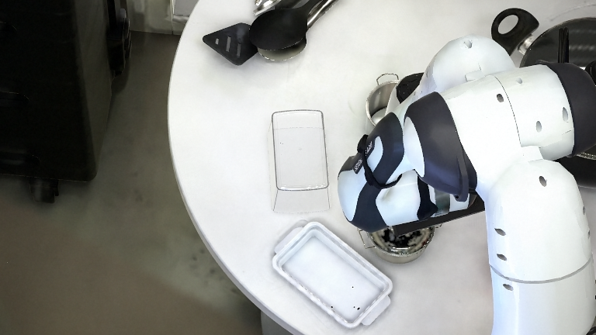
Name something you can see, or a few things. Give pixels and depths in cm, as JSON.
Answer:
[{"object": "slotted turner", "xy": [249, 51], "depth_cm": 287.2}, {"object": "clear plastic container", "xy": [292, 191], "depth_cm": 272.0}, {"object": "white rectangular kitchenware", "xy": [309, 249], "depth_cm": 273.7}, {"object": "silver pot", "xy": [403, 259], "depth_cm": 271.9}]

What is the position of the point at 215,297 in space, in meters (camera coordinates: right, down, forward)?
(-0.154, 0.242, 3.503)

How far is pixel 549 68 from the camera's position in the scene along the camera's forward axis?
2032 millimetres

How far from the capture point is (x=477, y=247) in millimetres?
2749

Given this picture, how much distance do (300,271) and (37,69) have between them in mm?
733

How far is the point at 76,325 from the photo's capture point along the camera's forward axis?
346.8cm

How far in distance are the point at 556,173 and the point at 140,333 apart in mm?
1632

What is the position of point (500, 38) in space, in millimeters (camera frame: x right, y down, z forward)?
(301, -192, 2800)

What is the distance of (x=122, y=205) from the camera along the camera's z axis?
11.793ft

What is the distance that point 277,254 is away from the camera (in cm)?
270.9

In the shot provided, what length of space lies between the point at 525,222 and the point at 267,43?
994 mm

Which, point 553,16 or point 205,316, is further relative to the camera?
point 205,316

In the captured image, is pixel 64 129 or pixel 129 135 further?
pixel 129 135

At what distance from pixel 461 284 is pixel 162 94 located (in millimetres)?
1163

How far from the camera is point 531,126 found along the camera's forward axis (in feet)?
6.515

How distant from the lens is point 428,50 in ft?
9.568

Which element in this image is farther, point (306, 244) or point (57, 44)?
point (57, 44)

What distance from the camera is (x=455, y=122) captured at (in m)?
1.982
